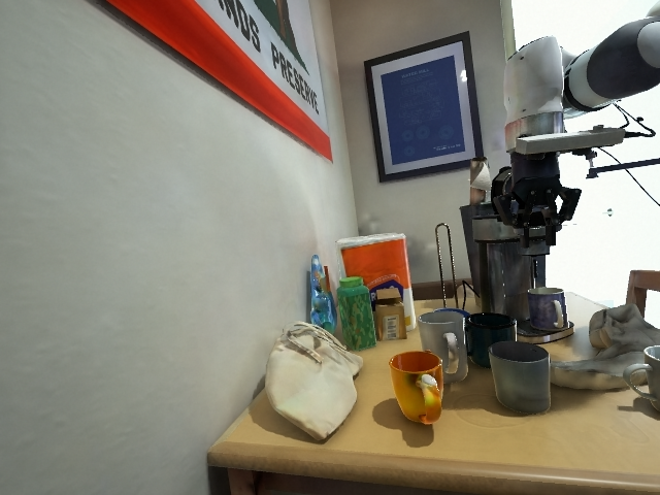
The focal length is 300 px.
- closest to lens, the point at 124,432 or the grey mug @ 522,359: The point at 124,432
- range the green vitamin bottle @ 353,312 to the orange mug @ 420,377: 13.8 inches
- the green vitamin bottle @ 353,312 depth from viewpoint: 31.9 inches
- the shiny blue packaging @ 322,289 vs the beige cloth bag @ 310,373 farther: The shiny blue packaging
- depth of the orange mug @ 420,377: 18.5 inches
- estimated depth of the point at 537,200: 21.4 inches
